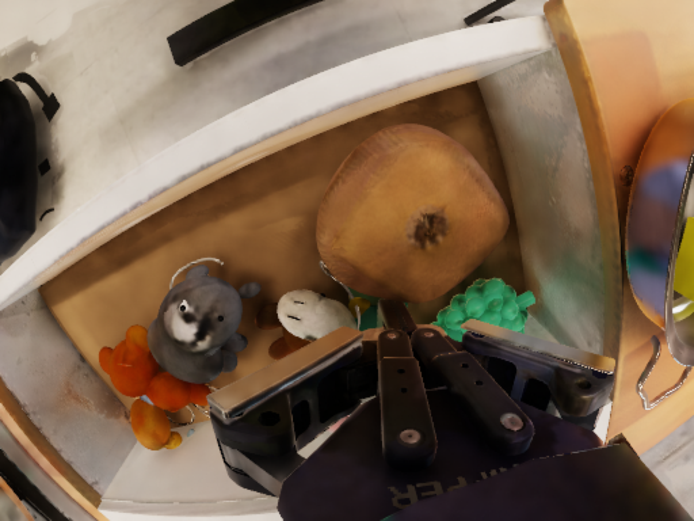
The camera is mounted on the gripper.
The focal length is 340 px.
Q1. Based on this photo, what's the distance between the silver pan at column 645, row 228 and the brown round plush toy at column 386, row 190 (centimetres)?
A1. 8.6 centimetres

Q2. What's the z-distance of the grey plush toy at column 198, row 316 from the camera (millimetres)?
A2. 148 millimetres

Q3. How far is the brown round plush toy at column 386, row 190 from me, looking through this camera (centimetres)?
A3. 11.5 centimetres

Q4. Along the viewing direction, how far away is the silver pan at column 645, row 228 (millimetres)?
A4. 74 millimetres

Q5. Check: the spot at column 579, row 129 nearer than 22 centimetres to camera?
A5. yes

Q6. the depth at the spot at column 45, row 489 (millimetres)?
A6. 137 millimetres

